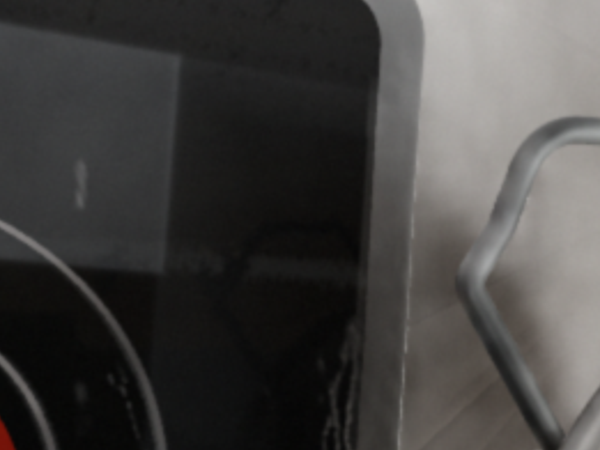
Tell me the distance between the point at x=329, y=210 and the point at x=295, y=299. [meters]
0.016 meters.
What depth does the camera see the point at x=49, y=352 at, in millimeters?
136 millimeters.
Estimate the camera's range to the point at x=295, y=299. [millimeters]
148 millimeters.
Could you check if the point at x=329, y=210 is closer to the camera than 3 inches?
No.
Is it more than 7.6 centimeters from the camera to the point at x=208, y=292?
Yes.
